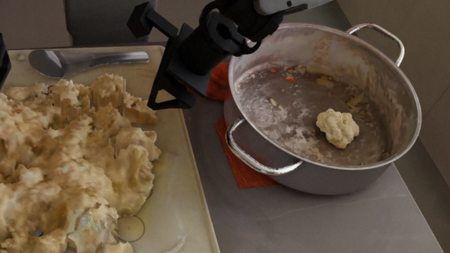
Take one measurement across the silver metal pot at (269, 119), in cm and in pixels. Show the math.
True size: about 32.1 cm
Edge pixels: (224, 108), (420, 108)
Size in pixels = 420 - 224 = 196 px
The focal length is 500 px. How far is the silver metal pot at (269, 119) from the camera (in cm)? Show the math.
Distance from the camera = focal length * true size / size in pixels = 500 * 32.1 / 196 = 81.9 cm
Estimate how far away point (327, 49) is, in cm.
93.6
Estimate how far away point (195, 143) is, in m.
0.826
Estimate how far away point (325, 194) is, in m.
0.803
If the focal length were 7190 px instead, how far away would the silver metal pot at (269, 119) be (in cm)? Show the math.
Distance from the camera = focal length * true size / size in pixels = 7190 * 32.1 / 196 = 1177.5 cm
